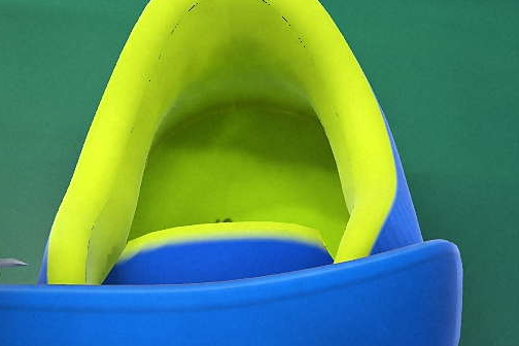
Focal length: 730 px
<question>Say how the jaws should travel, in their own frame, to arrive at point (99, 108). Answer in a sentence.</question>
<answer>Relative to the jaws and in their own frame, point (99, 108) is 3 centimetres left, 0 centimetres up and 4 centimetres forward.</answer>
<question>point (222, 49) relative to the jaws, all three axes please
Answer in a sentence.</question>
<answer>To bring the fingertips to point (222, 49), the gripper must move 1 centimetre left, 1 centimetre up and 5 centimetres forward.</answer>
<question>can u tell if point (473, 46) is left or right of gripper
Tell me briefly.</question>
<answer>Relative to the gripper, point (473, 46) is on the right.</answer>
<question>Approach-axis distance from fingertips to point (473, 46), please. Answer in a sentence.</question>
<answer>Only counting the approach direction, point (473, 46) is forward of the fingertip plane by 12 centimetres.</answer>
